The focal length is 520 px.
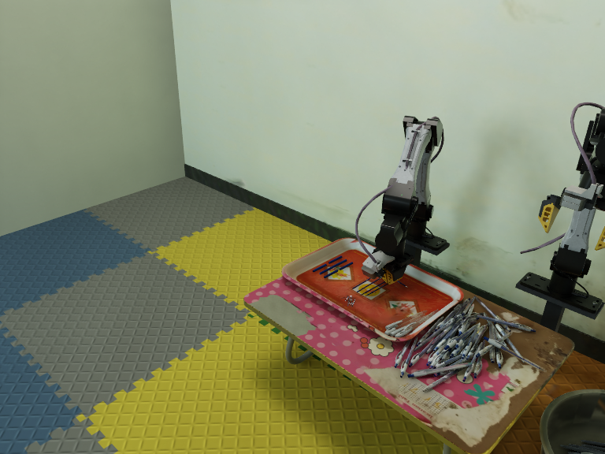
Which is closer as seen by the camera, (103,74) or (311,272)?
(311,272)

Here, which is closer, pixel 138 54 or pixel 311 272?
pixel 311 272

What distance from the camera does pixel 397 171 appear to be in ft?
4.385

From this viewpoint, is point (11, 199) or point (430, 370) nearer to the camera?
point (430, 370)

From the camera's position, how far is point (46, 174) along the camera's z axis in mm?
2264

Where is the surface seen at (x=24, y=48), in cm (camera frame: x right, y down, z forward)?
(-109.0, -70.0, 203.7)

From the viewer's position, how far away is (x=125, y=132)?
248.2 centimetres

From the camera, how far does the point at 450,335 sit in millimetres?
1244

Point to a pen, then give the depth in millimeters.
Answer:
[445, 369], 1147 millimeters

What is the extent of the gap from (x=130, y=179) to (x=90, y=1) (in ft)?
2.693

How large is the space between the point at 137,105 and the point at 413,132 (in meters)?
1.585

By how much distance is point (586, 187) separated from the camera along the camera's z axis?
3.446ft

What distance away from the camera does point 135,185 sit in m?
2.618

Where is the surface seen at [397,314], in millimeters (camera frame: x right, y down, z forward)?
(245, 226, 1337)

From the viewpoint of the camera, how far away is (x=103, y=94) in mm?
2338

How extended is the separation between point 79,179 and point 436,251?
1660 mm

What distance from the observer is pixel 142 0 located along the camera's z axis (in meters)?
2.326

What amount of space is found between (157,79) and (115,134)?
0.338 meters
